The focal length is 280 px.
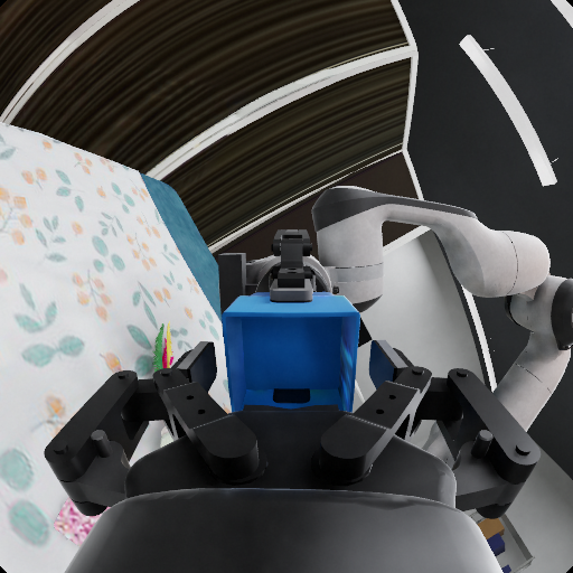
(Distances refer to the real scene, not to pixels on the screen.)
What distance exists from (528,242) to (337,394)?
0.413m

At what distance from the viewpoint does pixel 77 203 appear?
0.991 ft

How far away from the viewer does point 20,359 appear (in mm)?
143

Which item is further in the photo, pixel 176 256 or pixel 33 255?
pixel 176 256

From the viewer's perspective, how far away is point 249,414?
0.258 ft

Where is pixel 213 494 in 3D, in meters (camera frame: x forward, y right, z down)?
(0.024, -0.008, 0.023)

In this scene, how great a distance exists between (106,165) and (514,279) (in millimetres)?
739

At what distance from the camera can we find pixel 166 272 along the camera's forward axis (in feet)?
1.558

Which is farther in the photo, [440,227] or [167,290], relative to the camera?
[167,290]

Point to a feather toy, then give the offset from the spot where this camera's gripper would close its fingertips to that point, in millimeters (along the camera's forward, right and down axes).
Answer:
[160, 359], offset (150, -155, 50)

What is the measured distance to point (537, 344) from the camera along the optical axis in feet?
1.141

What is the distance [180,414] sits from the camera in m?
0.067

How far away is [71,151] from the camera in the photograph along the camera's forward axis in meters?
0.318

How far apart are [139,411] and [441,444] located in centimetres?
55.0

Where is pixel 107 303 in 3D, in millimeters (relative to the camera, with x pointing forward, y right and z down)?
(288, -218, 21)

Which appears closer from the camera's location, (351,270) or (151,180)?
(351,270)

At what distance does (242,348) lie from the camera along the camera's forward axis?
0.155 m

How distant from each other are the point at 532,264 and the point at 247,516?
484 mm
